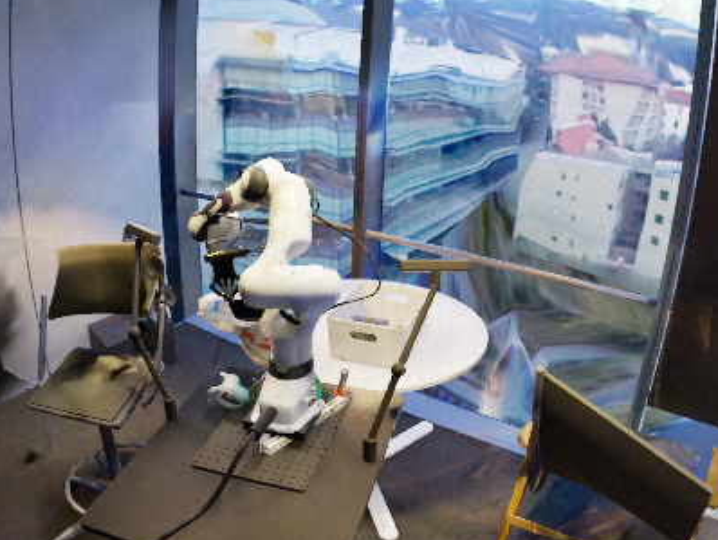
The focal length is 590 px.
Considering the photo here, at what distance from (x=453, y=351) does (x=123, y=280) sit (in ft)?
4.087

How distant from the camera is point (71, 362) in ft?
7.031

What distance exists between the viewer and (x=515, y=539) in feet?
7.131

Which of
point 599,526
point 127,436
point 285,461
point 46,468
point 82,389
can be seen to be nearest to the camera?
point 285,461

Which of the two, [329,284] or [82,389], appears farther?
[82,389]

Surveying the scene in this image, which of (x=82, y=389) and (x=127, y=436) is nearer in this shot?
(x=82, y=389)

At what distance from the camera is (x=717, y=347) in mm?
2048

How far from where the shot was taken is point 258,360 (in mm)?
2070

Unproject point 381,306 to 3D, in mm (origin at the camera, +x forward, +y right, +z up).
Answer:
(2359, 90, -144)

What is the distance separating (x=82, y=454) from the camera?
102.70 inches

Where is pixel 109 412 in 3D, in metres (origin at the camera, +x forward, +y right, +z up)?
(1.924, -0.892, -0.491)

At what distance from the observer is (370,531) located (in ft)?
7.337

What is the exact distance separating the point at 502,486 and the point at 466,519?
0.289 m

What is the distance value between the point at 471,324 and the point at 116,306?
1.407 metres

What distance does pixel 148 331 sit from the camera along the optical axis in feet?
7.135

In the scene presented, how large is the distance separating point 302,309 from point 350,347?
2.098 feet

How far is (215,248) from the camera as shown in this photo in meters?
1.995
